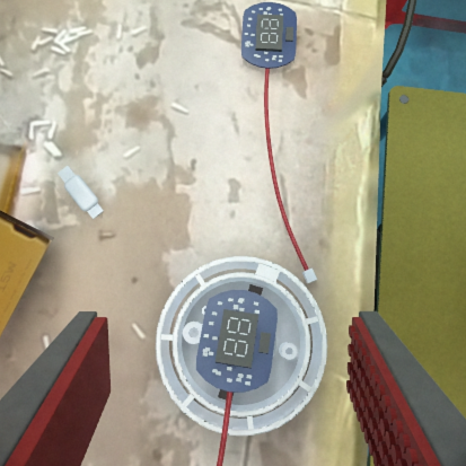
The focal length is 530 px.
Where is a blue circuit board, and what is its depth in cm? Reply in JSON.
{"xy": [243, 357], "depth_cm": 16.0}
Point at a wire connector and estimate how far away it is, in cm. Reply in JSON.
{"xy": [309, 272], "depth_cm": 19.8}
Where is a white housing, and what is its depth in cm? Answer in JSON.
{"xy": [279, 389], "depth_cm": 17.4}
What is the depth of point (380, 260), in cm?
64.6
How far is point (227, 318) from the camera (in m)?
0.17
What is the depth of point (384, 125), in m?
0.77
